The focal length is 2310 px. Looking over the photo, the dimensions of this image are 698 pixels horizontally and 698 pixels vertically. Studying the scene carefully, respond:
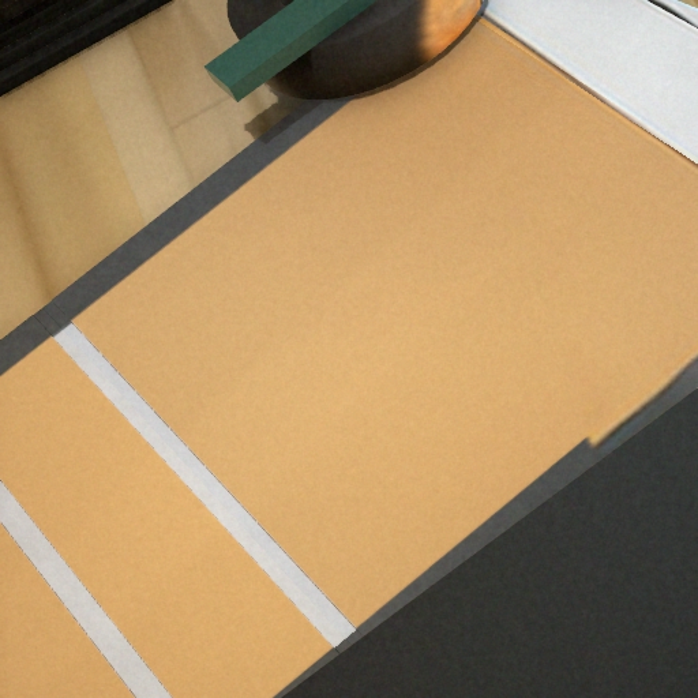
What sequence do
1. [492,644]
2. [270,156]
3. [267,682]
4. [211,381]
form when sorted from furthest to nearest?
[270,156], [211,381], [267,682], [492,644]

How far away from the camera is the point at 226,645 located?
678mm

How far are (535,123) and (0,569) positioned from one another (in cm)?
23.0

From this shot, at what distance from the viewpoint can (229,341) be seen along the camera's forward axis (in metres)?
0.764

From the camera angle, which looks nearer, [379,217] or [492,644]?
[492,644]

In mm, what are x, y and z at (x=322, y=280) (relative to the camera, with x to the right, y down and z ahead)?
(-9, -23, 766)

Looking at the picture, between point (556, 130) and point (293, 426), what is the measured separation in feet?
0.448

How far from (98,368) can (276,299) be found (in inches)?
2.62

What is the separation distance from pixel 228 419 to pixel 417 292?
0.073 metres

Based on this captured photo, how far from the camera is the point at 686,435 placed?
505mm

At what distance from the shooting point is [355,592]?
67.1 cm

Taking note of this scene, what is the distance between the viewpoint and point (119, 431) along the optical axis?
2.484 feet

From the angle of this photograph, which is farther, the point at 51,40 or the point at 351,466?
the point at 51,40

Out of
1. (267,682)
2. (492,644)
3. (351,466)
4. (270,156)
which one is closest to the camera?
(492,644)

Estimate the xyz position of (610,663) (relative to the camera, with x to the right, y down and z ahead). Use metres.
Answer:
(0.054, 0.064, 0.474)

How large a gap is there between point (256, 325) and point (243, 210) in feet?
0.192

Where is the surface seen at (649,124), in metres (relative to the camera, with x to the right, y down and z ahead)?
(0.098, -0.073, 0.753)

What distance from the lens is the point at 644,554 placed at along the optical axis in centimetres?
48.8

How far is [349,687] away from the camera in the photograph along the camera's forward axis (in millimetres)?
497

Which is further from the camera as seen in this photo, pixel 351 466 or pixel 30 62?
pixel 30 62

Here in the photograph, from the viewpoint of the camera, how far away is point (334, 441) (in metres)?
0.715

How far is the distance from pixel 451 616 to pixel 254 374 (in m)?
0.262

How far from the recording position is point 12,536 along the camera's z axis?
29.37 inches
